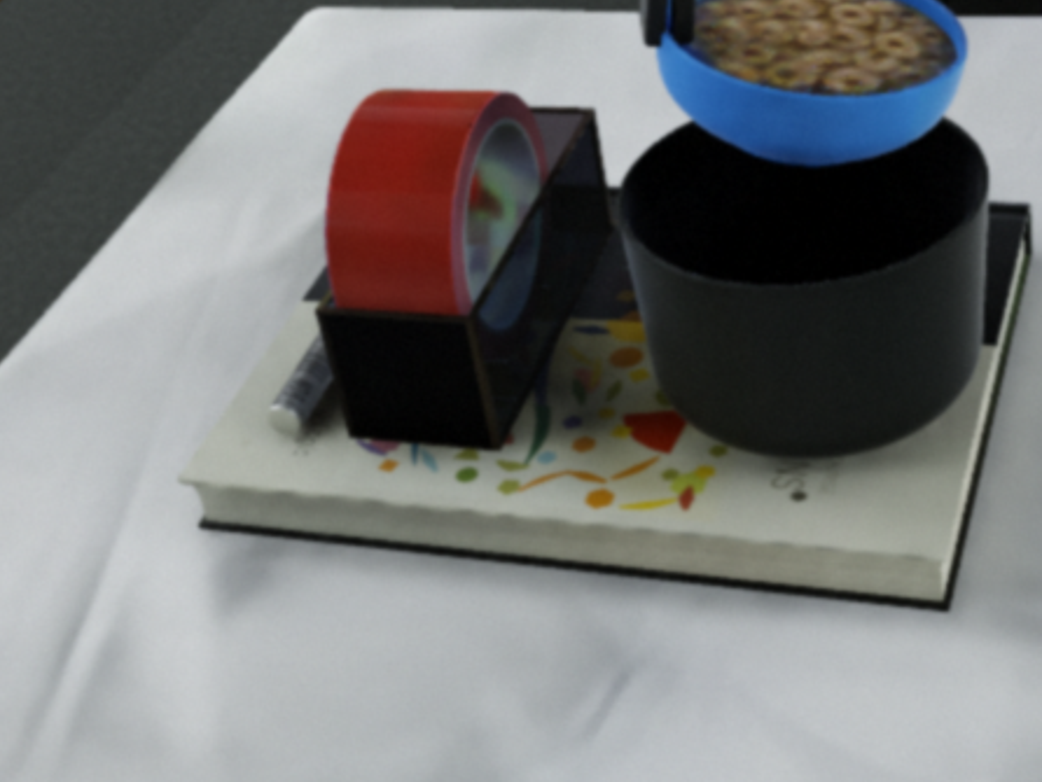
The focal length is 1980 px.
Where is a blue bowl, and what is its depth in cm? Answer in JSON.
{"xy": [849, 47], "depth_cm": 63.8}
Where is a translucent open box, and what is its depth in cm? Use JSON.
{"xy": [407, 376], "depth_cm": 70.9}
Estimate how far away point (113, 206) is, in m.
2.45
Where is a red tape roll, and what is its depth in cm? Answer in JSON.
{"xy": [414, 229], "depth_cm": 67.9}
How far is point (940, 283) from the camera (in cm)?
64.1
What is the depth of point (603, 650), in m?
0.67
